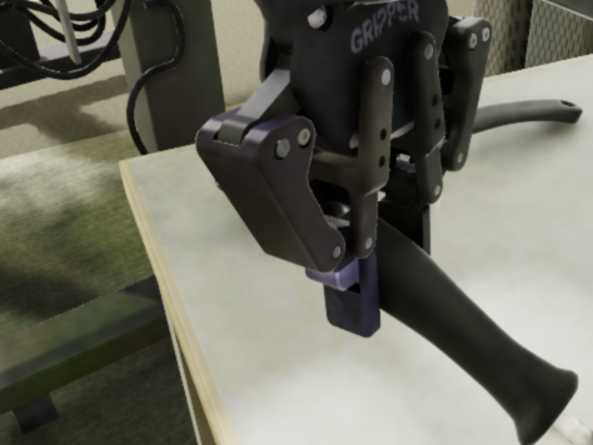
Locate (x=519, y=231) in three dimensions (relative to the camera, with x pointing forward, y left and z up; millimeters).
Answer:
(441, -140, -6)

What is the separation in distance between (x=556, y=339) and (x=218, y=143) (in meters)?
0.241

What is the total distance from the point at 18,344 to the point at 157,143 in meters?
0.315

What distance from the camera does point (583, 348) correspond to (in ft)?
1.177

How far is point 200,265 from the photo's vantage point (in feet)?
1.425

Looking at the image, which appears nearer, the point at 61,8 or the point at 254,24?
the point at 61,8

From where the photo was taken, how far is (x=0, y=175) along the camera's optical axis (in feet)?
4.662

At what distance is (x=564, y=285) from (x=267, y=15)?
0.868 ft

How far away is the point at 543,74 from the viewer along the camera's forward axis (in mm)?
622

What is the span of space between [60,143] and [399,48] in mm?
1382

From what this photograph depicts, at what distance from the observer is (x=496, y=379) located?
253 mm

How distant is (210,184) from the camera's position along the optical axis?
0.508 metres

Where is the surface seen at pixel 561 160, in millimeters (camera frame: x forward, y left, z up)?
(506, -190, 45)

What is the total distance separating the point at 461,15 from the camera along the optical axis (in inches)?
78.15

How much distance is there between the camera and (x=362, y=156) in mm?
231

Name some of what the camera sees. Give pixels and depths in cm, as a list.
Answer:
- black cooking spoon (556,106): 52.8 cm
- small black saucepan (425,295): 26.3 cm

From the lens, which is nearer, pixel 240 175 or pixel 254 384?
pixel 240 175

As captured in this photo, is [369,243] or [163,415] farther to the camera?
[163,415]
